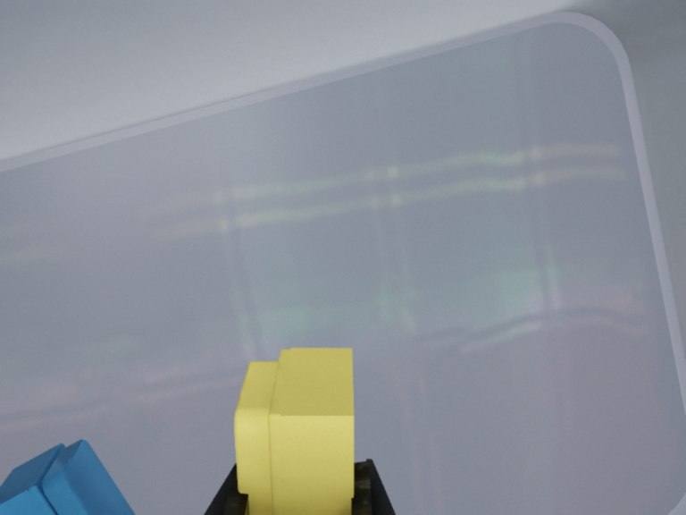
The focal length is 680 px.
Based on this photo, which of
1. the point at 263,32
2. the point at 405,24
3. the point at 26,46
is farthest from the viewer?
the point at 405,24

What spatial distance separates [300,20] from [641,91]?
108 millimetres

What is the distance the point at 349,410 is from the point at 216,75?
6.3 cm

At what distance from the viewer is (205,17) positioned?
80 millimetres

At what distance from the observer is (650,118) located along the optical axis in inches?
6.59

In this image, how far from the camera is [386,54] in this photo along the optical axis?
0.155 metres

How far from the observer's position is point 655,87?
162 millimetres

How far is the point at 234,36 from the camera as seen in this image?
9.4cm

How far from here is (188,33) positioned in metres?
0.085

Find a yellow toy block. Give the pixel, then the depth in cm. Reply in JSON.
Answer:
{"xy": [308, 391], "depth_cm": 11.0}

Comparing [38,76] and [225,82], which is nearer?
[38,76]

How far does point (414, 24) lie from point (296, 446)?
78mm

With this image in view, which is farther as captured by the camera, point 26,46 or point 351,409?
point 351,409

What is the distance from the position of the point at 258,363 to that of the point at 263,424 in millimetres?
17

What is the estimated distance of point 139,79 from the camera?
10.4cm

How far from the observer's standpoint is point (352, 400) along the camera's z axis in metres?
0.107

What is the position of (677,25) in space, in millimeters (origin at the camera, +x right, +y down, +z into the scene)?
(73, -51, 147)

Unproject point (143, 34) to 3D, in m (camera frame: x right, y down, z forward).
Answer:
(-0.023, -0.026, 0.079)
